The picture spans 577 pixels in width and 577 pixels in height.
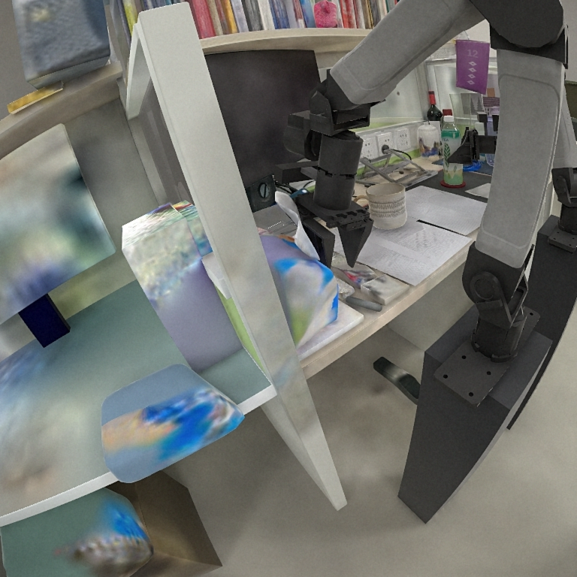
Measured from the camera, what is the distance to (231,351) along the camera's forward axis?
44.1 centimetres

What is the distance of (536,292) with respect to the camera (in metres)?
0.565

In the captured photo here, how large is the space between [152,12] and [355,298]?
0.447 metres

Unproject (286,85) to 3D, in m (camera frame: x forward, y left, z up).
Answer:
(0.661, 0.005, 0.532)

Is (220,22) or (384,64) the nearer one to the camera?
(384,64)

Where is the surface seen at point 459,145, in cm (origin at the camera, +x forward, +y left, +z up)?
(71.3, -50.3, 42.1)

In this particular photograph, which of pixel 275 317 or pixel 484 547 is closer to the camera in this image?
pixel 275 317

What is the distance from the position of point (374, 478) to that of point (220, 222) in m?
0.980

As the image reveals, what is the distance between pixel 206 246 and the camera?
358 millimetres

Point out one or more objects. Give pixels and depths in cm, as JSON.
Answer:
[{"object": "white pot", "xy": [433, 137], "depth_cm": 102.1}, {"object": "tea bottle", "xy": [451, 171], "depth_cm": 76.3}, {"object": "grey metal laptop stand", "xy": [360, 179], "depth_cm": 100.0}]

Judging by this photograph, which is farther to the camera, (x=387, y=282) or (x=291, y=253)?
(x=387, y=282)

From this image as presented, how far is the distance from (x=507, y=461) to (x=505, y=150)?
104.8 cm

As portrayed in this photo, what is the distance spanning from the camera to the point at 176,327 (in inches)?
14.92

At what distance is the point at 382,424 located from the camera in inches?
39.77

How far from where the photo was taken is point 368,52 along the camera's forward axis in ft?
0.773

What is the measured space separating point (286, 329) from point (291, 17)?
762mm

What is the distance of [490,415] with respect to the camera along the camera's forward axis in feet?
0.939

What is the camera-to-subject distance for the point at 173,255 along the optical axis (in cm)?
34.0
